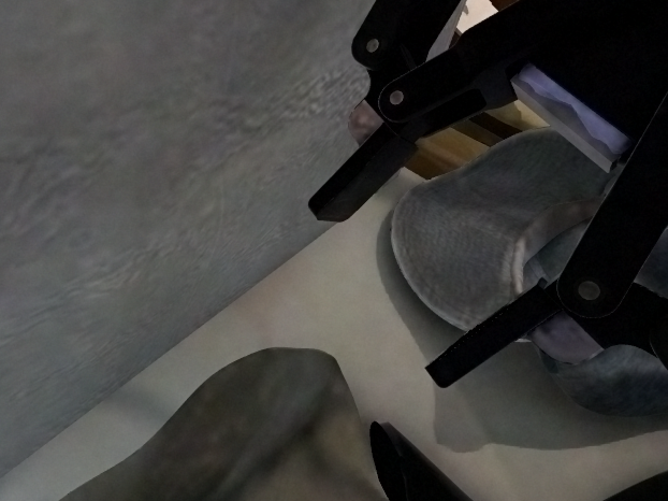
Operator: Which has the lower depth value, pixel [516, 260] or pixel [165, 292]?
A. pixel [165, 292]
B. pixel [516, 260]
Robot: A. pixel [165, 292]
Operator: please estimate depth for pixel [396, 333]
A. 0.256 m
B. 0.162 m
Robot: A. 0.256 m
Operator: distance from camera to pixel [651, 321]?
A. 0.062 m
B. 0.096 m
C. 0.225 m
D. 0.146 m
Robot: B. 0.096 m
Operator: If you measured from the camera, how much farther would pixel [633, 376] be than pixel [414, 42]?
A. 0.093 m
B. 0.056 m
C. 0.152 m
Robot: A. 0.093 m
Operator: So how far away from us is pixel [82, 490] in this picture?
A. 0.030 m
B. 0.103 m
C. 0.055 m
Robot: B. 0.103 m
